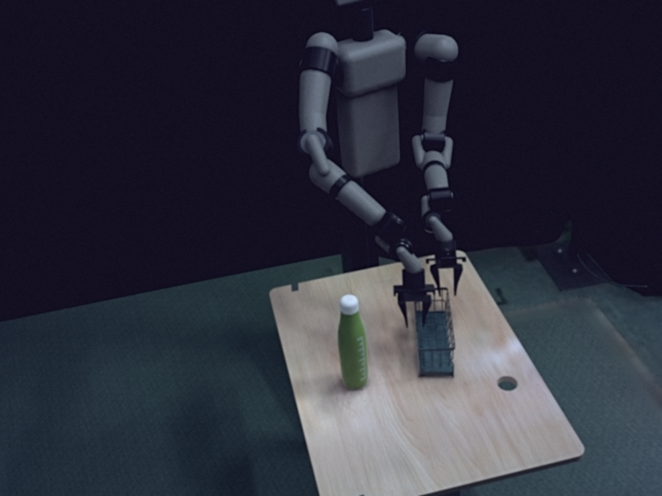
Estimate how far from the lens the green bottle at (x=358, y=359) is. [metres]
1.88 meters
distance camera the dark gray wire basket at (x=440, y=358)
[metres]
1.97 meters
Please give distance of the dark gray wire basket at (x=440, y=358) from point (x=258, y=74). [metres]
1.48 meters
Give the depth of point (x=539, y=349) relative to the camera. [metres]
2.96 meters
